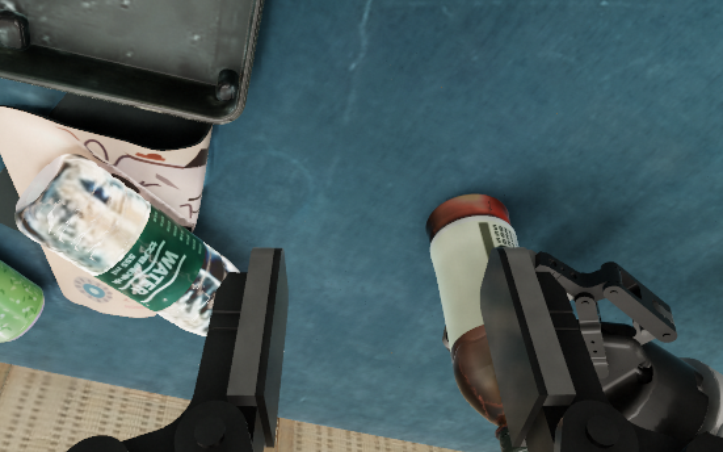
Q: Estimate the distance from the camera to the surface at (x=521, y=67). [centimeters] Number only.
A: 36.1
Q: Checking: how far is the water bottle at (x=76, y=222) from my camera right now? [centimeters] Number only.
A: 35.1
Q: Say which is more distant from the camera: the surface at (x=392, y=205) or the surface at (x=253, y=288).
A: surface at (x=392, y=205)
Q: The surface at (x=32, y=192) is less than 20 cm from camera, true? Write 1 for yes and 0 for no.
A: 0
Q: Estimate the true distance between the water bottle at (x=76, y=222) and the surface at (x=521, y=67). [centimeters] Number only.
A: 30.1
